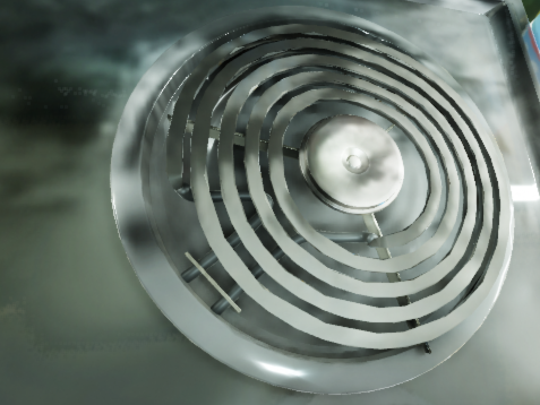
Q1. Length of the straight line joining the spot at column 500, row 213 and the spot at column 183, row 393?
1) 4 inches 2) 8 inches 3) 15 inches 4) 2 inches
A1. 2

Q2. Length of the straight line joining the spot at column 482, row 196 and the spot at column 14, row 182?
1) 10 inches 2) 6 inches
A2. 1

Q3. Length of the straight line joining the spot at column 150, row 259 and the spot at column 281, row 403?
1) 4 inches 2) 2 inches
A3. 1

